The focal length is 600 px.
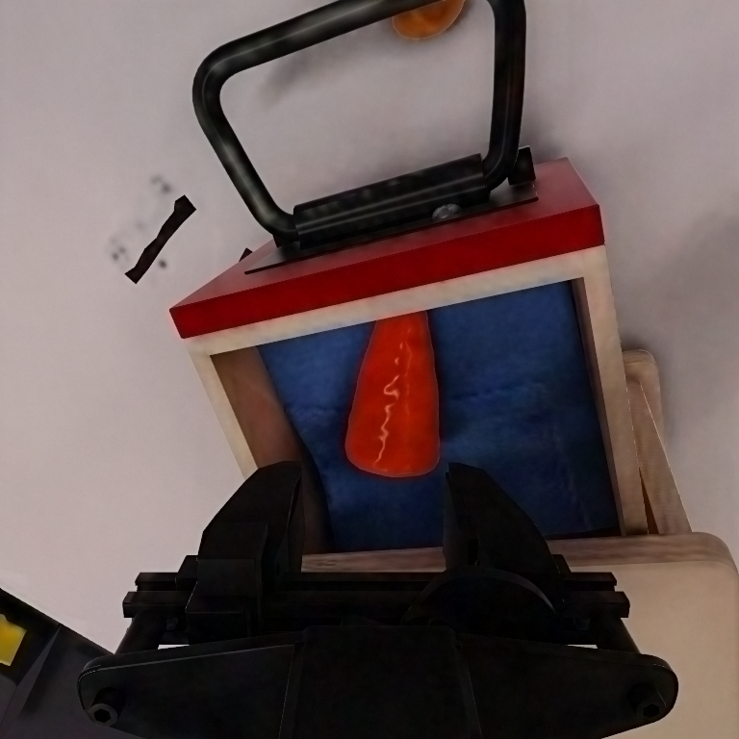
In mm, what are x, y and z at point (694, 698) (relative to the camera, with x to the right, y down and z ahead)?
(97, 98, 179)

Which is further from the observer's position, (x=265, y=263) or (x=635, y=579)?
(x=265, y=263)

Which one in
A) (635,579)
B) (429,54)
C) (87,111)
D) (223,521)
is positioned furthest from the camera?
(87,111)

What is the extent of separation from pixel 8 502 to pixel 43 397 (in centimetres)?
9.7

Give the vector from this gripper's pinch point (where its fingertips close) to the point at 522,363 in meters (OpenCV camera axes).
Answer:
(0.050, -0.038, 0.038)

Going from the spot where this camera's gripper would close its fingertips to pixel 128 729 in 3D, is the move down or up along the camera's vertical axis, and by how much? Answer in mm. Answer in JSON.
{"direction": "down", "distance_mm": 27}

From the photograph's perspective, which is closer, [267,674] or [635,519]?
[267,674]

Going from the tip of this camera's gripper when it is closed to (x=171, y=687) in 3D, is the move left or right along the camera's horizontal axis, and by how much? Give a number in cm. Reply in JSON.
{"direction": "left", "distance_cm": 3.5}

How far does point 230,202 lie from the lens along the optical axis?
24.5cm

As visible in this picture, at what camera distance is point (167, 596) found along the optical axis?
0.120 metres

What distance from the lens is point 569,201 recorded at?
5.58 inches

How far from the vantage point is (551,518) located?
20.8 cm

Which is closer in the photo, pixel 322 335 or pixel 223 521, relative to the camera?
pixel 223 521

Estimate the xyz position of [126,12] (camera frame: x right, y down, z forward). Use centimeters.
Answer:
(-8.7, -12.8, 21.6)

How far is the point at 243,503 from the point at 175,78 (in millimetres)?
169

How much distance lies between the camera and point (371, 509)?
223 millimetres

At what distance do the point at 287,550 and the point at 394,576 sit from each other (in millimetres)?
24

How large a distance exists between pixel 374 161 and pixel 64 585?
352 millimetres

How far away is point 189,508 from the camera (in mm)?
343

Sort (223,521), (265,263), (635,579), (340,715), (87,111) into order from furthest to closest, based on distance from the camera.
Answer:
(87,111)
(265,263)
(635,579)
(223,521)
(340,715)

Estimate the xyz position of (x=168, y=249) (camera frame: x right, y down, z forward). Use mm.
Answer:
(-87, -52, 261)

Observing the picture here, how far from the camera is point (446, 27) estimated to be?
194 millimetres

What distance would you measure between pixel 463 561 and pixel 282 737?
5.7 cm

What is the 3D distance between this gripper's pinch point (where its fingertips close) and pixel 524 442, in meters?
0.072

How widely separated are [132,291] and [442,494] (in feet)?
0.546

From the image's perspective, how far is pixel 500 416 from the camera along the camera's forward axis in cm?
21.3

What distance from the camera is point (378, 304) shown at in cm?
15.3
